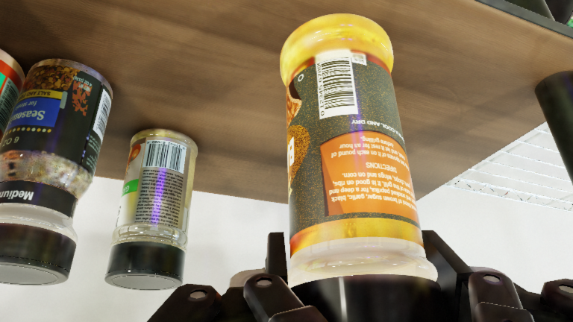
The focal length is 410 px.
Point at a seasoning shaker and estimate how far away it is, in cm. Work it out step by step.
Position in the image: (160, 189)
Edges: (123, 186), (191, 194)
Apparent span = √((191 - 123)² + (194 - 186)²) = 68 px
Actual span ≈ 5.1 cm
Distance = focal length · actual span / apparent span = 410 · 5.1 / 68 = 30.8 cm
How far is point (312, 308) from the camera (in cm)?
9.7
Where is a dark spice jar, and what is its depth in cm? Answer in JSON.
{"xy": [61, 159], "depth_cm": 22.8}
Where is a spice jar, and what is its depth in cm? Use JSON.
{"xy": [350, 68], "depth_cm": 16.5}
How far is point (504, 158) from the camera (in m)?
0.840
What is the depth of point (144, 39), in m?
0.246
